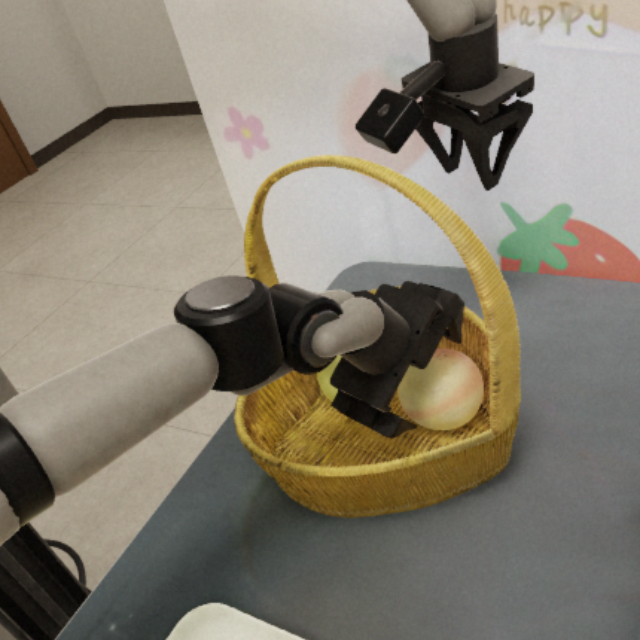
<question>I'd like to know which is nearer the camera: the point at (343,456) or the point at (61,552).
[A] the point at (61,552) [B] the point at (343,456)</question>
<answer>B</answer>
<question>The point at (27,506) or the point at (478,119), farther from camera?
[A] the point at (478,119) [B] the point at (27,506)</question>
<answer>A</answer>
<question>Give me the range from the camera to the point at (335,405).
[A] 59 centimetres [B] 25 centimetres [C] 38 centimetres [D] 92 centimetres</question>
<answer>A</answer>
<question>Find the distance between the point at (363,447) and the camera.
[A] 199 centimetres [B] 94 centimetres [C] 64 centimetres [D] 137 centimetres</question>
<answer>C</answer>
<question>Looking at this photo, what's the depth of the point at (466,107)?
[A] 56 centimetres [B] 107 centimetres</question>
<answer>A</answer>
